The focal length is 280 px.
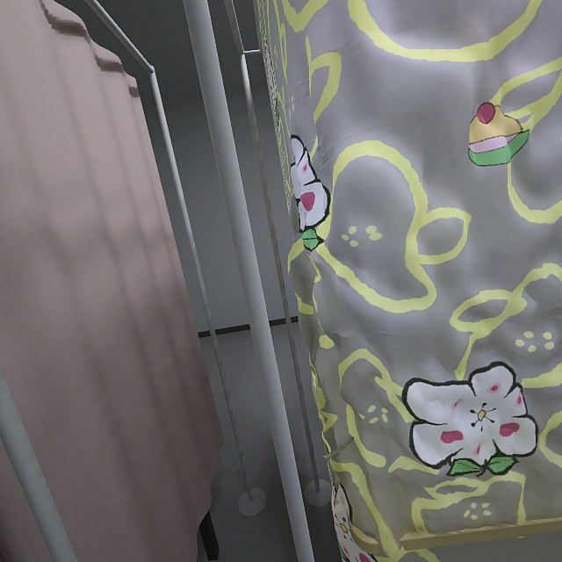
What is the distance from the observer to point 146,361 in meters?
0.79

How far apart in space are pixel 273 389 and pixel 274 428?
0.169 feet

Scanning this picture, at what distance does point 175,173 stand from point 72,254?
596 mm

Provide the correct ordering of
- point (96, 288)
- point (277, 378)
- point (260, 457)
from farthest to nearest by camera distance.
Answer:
point (260, 457)
point (96, 288)
point (277, 378)

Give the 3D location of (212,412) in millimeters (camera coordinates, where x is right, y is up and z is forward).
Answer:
(-304, -579, 1230)

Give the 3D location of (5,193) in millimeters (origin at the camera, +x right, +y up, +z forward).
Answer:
(-446, 142, 452)

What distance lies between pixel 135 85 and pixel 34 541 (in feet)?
4.16

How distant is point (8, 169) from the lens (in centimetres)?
45.6

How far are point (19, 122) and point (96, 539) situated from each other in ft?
2.65

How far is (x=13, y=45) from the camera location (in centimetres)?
52.6

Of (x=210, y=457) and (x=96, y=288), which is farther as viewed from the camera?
(x=210, y=457)

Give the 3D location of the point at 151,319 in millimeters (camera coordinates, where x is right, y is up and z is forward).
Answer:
(-386, -114, 832)

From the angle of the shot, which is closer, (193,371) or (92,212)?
(92,212)

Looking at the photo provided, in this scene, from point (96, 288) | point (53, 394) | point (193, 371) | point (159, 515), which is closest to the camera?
point (53, 394)

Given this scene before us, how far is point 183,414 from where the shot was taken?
0.92 meters

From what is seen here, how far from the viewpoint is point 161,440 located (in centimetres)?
75.8

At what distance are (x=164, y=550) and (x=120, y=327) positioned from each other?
1.967 ft

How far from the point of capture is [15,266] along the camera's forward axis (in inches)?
18.14

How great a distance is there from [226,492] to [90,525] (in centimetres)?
110.0

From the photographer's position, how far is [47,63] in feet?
1.90

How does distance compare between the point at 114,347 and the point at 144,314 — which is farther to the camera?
the point at 144,314

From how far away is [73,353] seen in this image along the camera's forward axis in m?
0.52

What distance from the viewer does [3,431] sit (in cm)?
33.5
